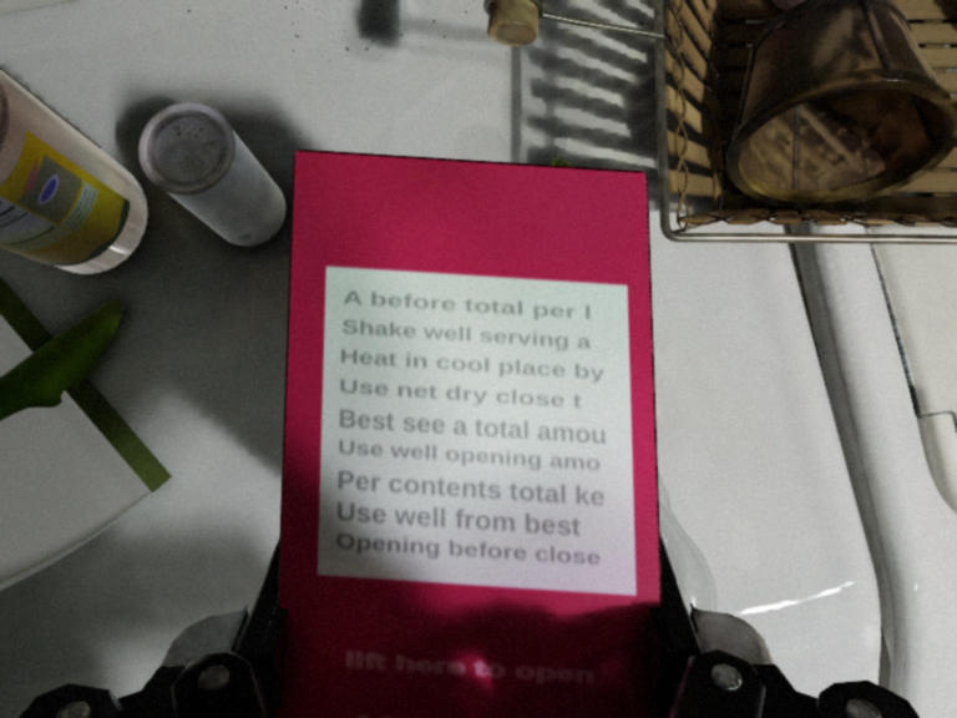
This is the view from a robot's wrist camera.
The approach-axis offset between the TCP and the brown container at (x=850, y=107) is 248 millimetres.
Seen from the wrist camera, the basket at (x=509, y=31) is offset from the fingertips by 13 millimetres right.
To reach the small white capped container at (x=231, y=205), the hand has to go left.
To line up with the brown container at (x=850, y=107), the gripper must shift right.
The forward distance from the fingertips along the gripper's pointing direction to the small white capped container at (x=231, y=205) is 203 millimetres.
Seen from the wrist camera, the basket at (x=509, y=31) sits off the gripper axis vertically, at 91 millimetres up.
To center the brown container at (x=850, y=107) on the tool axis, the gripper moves 183 millimetres right and 52 millimetres up.
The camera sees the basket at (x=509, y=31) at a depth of 268 millimetres.
